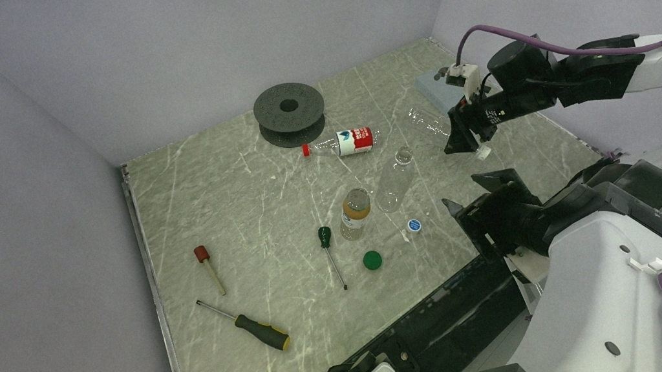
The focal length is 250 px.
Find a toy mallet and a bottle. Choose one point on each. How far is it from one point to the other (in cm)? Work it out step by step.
Toy mallet: pixel (200, 250), depth ≈ 54.4 cm
Bottle: pixel (352, 230), depth ≈ 50.9 cm
Offset in the image plane ≈ 32.7 cm
Depth offset = 54.4 − 50.9 = 3.5 cm
Straight-line distance = √(offset in the image plane² + depth offset²) = √(32.7² + 3.5²) = 32.9 cm
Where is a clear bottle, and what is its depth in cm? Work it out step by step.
Pixel: (392, 191)
Opposite edges: (381, 172), (409, 186)
Apparent size = √((409 − 381)² + (186 − 172)²) = 31 px
True size ≈ 6.3 cm
Depth = focal length × true size ÷ apparent size = 250 × 6.3 ÷ 31 = 50.8 cm
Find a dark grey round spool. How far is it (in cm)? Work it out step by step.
Pixel: (291, 108)
Opposite edges: (254, 115), (323, 115)
Apparent size = 323 − 254 = 69 px
True size ≈ 20.8 cm
Depth = focal length × true size ÷ apparent size = 250 × 20.8 ÷ 69 = 75.4 cm
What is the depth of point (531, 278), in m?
0.361
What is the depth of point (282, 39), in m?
0.717
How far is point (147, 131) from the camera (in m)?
0.688
